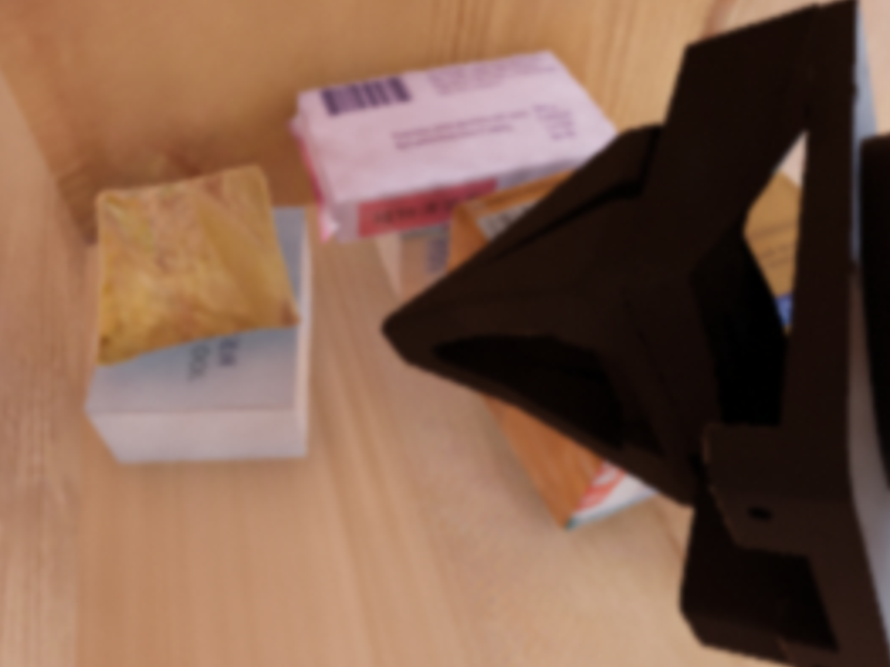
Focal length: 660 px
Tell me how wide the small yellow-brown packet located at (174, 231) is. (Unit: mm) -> 57 mm
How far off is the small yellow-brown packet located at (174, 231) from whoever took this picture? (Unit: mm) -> 218 mm
